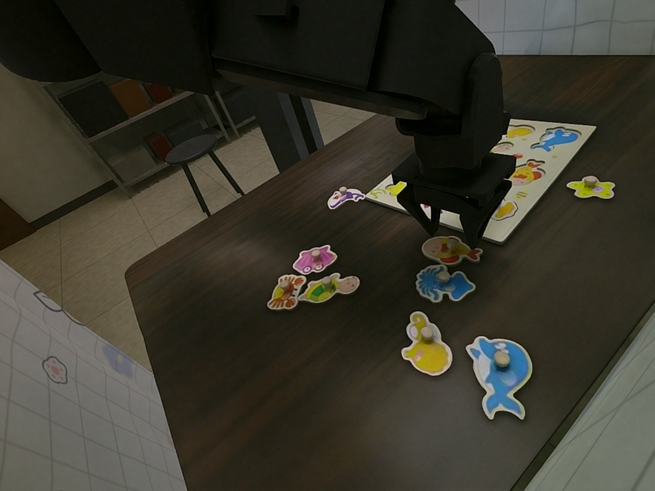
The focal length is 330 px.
- estimated depth of point (637, 51): 25.0in
- measured distance point (637, 51) to point (647, 488): 35.2in
- camera-to-point (79, 487) distance: 17.5in
- depth reading for point (403, 458): 10.4in
